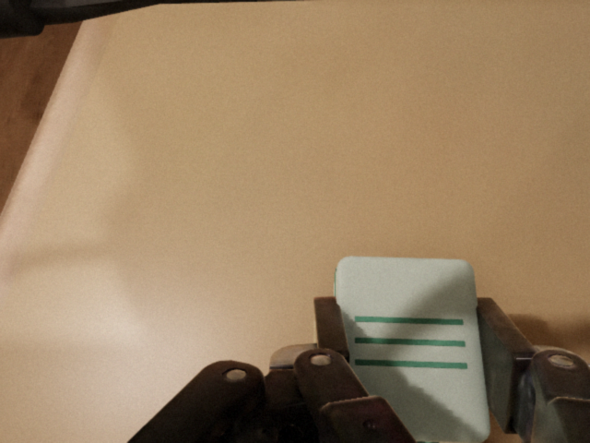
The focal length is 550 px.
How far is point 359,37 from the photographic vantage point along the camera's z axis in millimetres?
268

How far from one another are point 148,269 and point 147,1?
0.605 ft

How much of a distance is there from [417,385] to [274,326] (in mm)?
86

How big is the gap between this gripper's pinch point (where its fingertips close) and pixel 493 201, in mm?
84

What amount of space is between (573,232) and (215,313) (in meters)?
0.147

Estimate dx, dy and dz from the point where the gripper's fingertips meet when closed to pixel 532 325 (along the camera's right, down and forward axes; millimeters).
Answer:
(56, 7, 35)

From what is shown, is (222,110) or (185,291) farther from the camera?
(222,110)

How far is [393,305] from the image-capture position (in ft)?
0.511

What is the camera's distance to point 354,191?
9.35 inches

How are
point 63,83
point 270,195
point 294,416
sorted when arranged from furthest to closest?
point 63,83 > point 270,195 > point 294,416

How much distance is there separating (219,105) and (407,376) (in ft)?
0.559

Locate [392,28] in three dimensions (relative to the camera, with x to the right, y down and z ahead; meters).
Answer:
(0.047, -0.094, 0.266)

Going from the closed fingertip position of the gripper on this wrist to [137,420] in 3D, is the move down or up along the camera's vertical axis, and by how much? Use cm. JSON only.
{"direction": "down", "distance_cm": 4.8}

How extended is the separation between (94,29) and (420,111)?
18.9 cm

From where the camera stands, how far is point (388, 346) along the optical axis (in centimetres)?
15.1

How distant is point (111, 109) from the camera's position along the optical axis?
28.2 cm

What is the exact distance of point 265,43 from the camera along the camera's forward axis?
278mm

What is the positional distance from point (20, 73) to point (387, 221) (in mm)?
1436

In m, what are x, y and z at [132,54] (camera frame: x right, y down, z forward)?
(-0.087, -0.089, 0.294)

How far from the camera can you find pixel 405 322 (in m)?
0.154

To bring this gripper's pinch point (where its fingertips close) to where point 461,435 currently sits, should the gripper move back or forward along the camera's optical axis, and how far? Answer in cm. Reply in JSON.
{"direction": "back", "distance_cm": 2.7}

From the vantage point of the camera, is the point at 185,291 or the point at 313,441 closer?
the point at 313,441

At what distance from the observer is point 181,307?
23.3 centimetres

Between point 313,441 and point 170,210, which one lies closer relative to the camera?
point 313,441

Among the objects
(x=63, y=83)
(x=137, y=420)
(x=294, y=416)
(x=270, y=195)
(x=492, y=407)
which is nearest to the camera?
(x=294, y=416)

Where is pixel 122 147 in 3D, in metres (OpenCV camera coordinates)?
(-0.086, -0.037, 0.272)

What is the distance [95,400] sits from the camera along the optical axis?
22.5 cm
